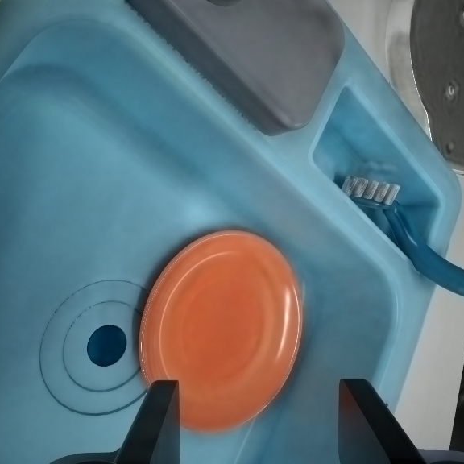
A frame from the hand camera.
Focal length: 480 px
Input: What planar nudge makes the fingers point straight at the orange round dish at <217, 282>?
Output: 0.015m to the left; 0.010m up
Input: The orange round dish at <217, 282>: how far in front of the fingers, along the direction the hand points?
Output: 0.125m
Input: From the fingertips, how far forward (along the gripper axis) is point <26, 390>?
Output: 0.073m
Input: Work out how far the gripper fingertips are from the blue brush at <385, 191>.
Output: 0.151m
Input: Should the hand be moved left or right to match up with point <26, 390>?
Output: left
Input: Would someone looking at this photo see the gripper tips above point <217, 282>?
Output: no
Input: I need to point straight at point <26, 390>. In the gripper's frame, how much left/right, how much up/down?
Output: 0.087m to the left; 0.023m down
